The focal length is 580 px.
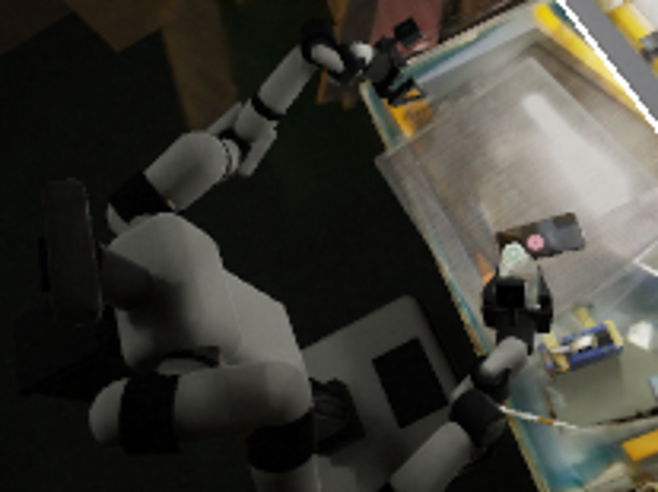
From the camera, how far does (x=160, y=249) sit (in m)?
0.754

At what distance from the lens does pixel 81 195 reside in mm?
668

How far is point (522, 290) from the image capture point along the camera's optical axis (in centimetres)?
82.0

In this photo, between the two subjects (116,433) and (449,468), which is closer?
(116,433)

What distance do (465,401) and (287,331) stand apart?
358 millimetres

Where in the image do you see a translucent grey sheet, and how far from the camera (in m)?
(548, 160), 1.155 m

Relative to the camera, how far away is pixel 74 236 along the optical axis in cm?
63.3

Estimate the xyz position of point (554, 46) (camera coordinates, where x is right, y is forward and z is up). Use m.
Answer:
(0.510, 1.247, 0.452)

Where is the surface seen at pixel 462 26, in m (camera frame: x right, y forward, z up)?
(0.399, 1.658, 0.655)

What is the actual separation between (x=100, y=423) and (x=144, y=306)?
0.448 ft

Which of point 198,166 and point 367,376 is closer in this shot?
point 198,166

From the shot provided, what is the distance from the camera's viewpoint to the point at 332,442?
155.6 centimetres

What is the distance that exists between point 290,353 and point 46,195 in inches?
19.81

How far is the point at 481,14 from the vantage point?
1.648 meters

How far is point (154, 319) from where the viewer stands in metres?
0.717

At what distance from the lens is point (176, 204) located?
2.783 ft

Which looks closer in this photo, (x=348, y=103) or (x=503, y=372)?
(x=503, y=372)

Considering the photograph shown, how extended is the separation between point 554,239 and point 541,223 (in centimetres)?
4.0
